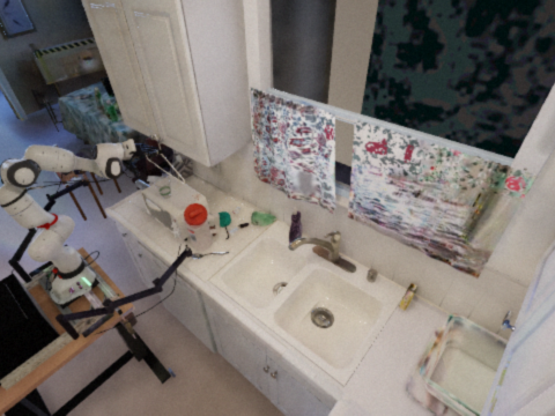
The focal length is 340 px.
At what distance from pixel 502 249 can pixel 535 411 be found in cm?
82.8

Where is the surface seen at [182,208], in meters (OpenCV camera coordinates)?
(-0.529, 0.003, 1.834)

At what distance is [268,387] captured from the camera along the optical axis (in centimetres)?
191.6

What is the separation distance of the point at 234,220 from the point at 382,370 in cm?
110.8

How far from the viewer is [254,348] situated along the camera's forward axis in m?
1.693

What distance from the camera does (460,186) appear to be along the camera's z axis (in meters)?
1.164

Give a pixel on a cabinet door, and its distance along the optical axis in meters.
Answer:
(104,27), 1.542 meters

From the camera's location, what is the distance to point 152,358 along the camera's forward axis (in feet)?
7.327

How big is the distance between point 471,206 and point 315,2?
2.390 meters

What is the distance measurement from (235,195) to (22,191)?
3.843ft

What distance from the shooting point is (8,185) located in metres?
1.317

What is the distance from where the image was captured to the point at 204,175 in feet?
7.660

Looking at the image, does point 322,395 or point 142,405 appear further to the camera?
point 142,405

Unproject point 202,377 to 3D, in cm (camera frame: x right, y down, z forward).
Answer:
(-50.5, 113.6, 224.6)

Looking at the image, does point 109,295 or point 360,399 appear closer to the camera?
point 360,399

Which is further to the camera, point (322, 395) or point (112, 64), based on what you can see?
point (112, 64)

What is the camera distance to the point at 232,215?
208.2 centimetres

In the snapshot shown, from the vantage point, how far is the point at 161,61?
4.613 ft
